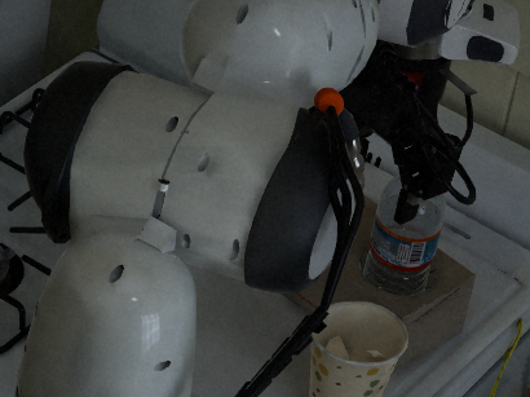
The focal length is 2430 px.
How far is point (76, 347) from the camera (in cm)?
149.4
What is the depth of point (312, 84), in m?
1.58
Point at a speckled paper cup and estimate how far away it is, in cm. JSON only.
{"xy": [353, 395], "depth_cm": 218.8}
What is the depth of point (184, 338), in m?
1.51
